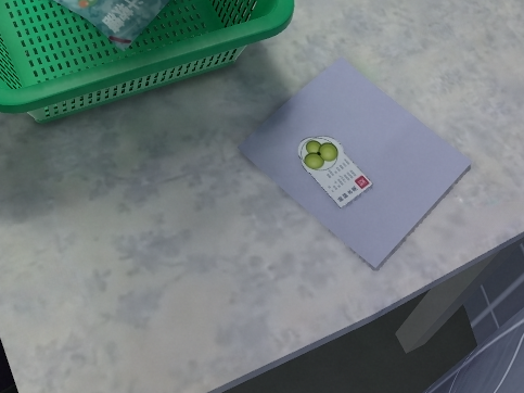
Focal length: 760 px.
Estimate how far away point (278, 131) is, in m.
0.677
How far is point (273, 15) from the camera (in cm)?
61.8
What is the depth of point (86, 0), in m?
0.703
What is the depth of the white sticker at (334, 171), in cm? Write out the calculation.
True size ≈ 7.0 cm
Endpoints: (307, 137), (355, 196)
Apparent size = √((355 − 307)² + (196 − 137)²) = 76 px
Distance from the camera = focal length × true size / apparent size = 760 × 7.0 / 76 = 70.0 cm
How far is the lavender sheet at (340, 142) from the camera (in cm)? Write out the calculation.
True size ≈ 15.9 cm
Endpoints: (290, 98), (423, 214)
Apparent size = √((423 − 290)² + (214 − 98)²) = 176 px
Distance from the camera = focal length × true size / apparent size = 760 × 15.9 / 176 = 68.7 cm
